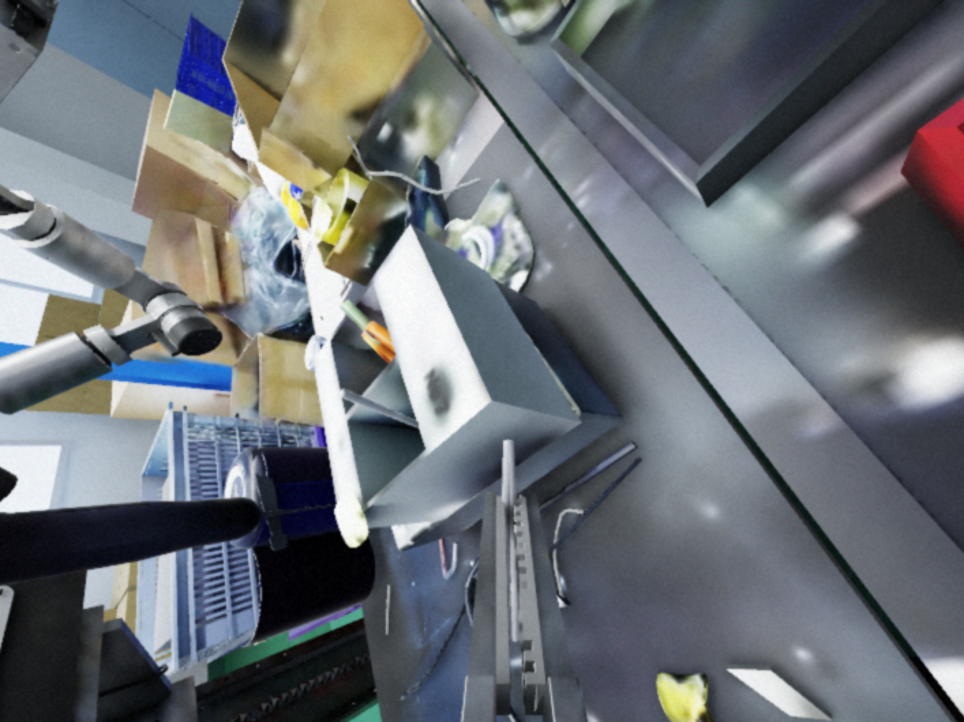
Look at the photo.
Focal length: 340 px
If we only count the gripper's forward direction, how far is the black tool handle @ x=51, y=552 from the fingertips in centimetres? Round it.
=> 6cm
Where's the black tool handle @ x=51, y=552 relative to the claw, left or right?
=> left
